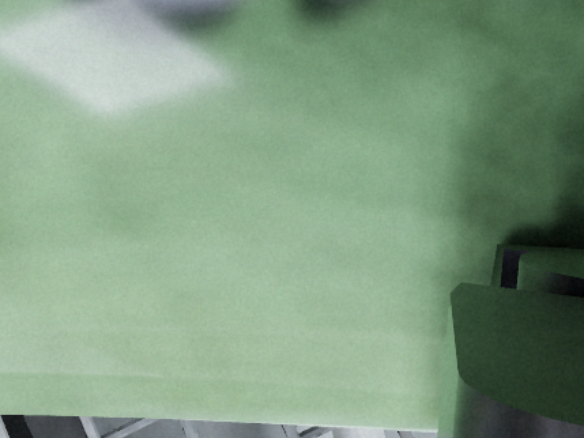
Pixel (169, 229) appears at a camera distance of 7.9 centimeters.
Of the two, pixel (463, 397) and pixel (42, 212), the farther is pixel (42, 212).
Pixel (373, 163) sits 7.7 centimeters from the camera.
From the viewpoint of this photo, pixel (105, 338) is 8.4 centimeters away.
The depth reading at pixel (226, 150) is 7.6 centimeters.
